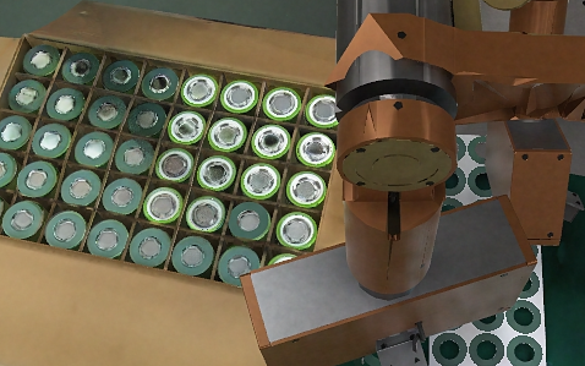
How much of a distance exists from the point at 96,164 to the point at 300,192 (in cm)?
17.2

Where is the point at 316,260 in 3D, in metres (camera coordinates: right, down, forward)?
(0.013, 0.042, 0.430)

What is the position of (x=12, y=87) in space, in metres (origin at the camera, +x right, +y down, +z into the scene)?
(-0.245, -0.084, 0.710)

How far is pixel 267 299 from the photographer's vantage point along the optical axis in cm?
42.2

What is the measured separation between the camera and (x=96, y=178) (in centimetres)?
65.7

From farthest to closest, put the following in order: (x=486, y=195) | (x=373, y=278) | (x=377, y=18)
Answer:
(x=486, y=195) > (x=373, y=278) > (x=377, y=18)

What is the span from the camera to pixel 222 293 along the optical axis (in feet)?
1.956

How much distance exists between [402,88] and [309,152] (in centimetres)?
35.0

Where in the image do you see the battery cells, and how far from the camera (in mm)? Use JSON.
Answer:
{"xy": [140, 116], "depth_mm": 678}

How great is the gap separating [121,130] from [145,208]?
7.6 centimetres

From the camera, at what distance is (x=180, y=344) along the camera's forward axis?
0.581 metres

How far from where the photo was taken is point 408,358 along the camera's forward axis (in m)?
0.474

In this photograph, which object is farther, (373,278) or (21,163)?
(21,163)

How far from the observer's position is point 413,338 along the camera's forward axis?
0.465 metres

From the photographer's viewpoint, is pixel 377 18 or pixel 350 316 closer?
pixel 377 18

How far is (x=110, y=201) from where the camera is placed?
0.647 m

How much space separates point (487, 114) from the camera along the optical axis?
13.00 inches

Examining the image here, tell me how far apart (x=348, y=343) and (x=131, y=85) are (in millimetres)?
344
